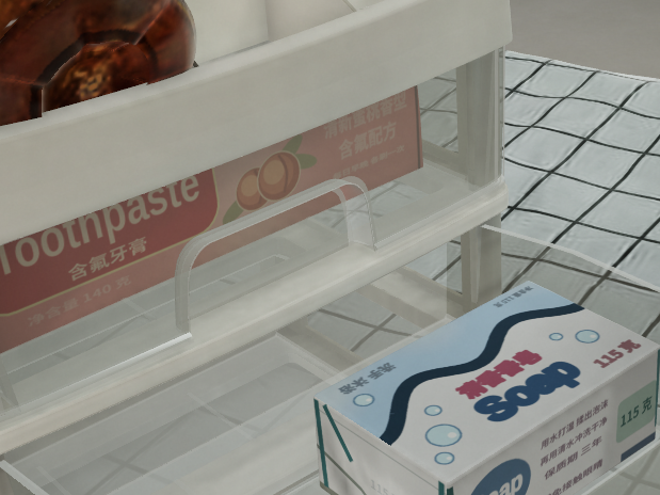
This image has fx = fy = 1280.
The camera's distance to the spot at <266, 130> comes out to 370 mm.
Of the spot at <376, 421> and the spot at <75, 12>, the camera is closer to the spot at <75, 12>.
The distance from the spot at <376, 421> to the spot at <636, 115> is 487 mm.
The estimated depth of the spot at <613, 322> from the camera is 415 mm.
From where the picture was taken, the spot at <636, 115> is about 809 mm away.
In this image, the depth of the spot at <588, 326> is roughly 414 mm.
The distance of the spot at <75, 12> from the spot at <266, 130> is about 75 mm.
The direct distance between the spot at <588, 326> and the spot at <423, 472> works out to 89 mm.
